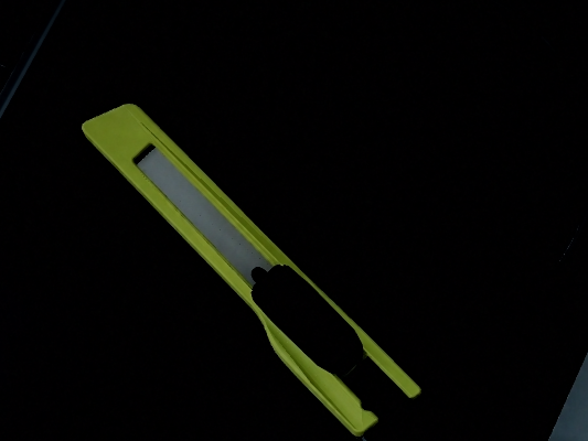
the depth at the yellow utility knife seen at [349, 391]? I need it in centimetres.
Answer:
Seen from the camera, the yellow utility knife seen at [349, 391] lies at a depth of 32 cm.
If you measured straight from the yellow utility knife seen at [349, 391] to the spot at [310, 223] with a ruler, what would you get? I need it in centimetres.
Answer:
The yellow utility knife seen at [349, 391] and the spot at [310, 223] sit about 4 cm from each other.
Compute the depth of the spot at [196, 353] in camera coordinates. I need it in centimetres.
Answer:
From the viewpoint of this photo, the spot at [196, 353] is 34 cm away.
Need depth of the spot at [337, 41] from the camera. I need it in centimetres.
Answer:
Measured from the camera, the spot at [337, 41] is 36 cm away.
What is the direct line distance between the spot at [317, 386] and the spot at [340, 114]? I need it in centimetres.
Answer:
The spot at [317, 386] and the spot at [340, 114] sit about 6 cm from each other.
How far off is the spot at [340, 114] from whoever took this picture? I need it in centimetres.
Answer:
The camera is separated from the spot at [340, 114] by 35 cm.
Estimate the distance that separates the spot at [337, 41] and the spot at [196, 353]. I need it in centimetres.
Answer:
The spot at [337, 41] and the spot at [196, 353] are 8 cm apart.
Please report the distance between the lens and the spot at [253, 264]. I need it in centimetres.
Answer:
The z-distance from the camera to the spot at [253, 264] is 34 cm.
